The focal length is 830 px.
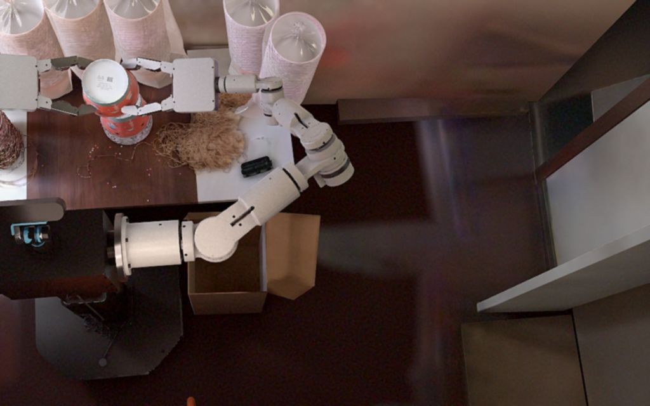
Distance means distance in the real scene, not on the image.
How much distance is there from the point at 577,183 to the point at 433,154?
664 millimetres

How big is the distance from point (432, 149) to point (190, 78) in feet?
4.986

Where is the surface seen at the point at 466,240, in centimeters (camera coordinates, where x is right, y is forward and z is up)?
(60.4, 355.8, -16.1)

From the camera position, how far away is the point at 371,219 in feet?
11.595

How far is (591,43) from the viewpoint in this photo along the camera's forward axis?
3179 mm

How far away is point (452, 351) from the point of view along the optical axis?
343.1 centimetres

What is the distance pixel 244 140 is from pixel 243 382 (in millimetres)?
1011

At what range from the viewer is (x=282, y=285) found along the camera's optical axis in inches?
112.99

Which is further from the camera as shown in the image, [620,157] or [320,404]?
[320,404]

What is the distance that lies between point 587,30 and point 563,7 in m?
0.241

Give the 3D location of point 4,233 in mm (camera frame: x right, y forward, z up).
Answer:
(-773, 2009, -74)

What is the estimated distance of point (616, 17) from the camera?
2.973 meters

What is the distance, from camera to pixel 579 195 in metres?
3.223

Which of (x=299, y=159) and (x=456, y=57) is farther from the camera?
(x=299, y=159)

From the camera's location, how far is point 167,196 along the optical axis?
2838 mm

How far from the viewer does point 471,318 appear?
11.404 ft

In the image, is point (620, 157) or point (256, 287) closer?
point (620, 157)

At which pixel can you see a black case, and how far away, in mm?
(251, 170), 2872 mm
